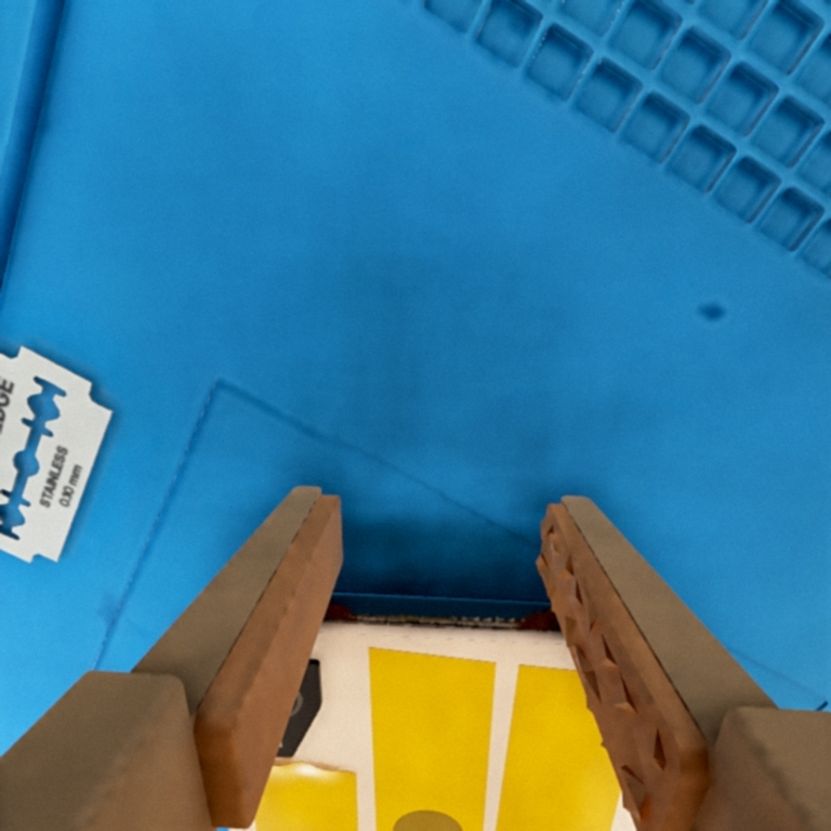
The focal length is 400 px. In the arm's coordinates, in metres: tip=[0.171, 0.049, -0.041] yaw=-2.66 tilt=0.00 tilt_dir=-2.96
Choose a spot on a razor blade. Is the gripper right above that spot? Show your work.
Razor blade: at (47, 490)
Spot straight below the gripper: (437, 494)
Gap right in the image: about -0.072 m
Gap up in the image: about 0.000 m
Image right, in the arm's axes = (cos(yaw), sin(yaw)) = (cos(-2.66), sin(-2.66)) = (-0.886, -0.463)
Image up, in the arm's axes = (-sin(yaw), cos(yaw)) = (0.463, -0.886)
Move = gap right * image right + gap up * image up = -0.072 * (-0.886, -0.463) + 0.000 * (0.463, -0.886) = (0.064, 0.033) m
New position = tip + move = (0.171, 0.049) + (0.064, 0.033) = (0.235, 0.082) m
Distance to move = sqrt(0.064^2 + 0.033^2) = 0.072 m
Lined up (within 0.02 m)? 0.072 >= 0.02, so no
